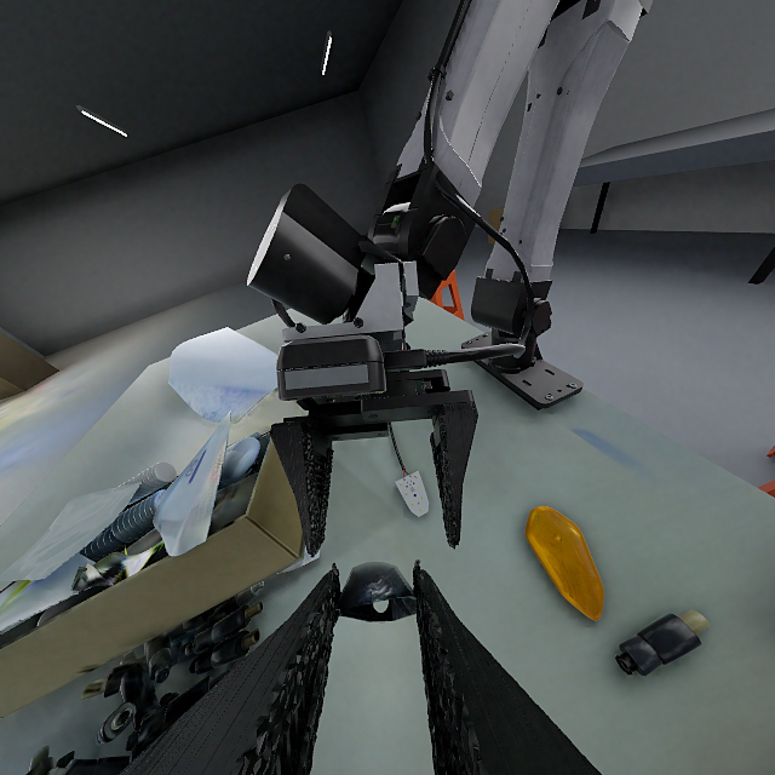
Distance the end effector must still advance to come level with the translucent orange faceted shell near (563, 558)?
8.7 cm

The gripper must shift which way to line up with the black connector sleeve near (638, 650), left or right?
right

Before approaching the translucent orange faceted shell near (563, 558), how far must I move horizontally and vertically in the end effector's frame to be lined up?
right 15.6 cm and down 6.9 cm

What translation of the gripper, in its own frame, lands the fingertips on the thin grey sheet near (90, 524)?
left 31.4 cm, down 7.2 cm and forward 13.4 cm

